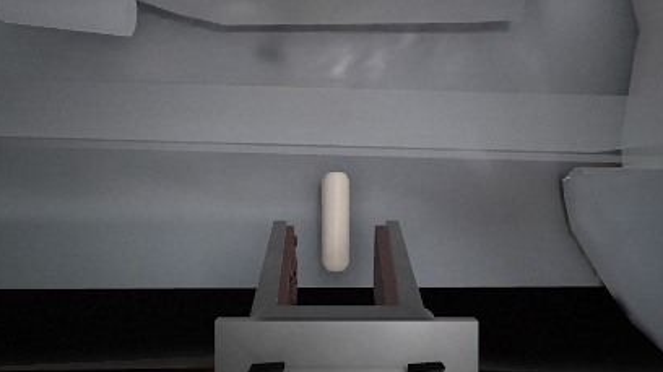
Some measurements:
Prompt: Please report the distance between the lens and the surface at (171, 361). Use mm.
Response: 350 millimetres

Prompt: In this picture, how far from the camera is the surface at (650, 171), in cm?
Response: 23.4 centimetres

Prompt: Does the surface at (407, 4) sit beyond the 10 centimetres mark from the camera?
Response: yes

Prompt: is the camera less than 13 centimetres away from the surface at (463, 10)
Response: no

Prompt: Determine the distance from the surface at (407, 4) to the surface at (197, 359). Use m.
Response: 0.209 metres

